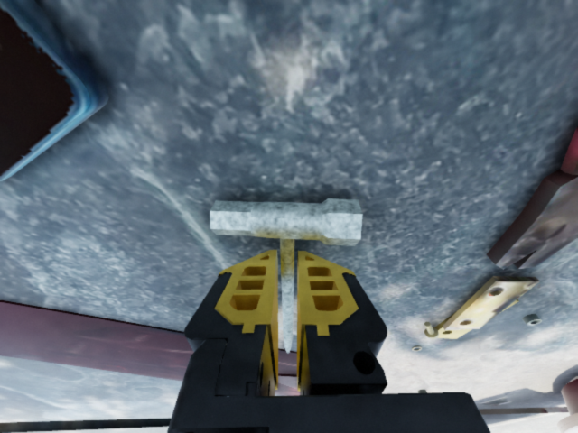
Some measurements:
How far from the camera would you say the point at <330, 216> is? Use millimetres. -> It's 100 millimetres away.
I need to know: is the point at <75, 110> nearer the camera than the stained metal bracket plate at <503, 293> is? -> Yes.
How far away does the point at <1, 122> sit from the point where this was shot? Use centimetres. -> I'd say 8.9 centimetres.
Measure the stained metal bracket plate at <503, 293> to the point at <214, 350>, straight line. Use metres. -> Around 0.196 metres, point to point.
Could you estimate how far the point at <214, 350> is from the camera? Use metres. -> I'd estimate 0.063 metres.
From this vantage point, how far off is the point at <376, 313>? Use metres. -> That's 0.078 metres.
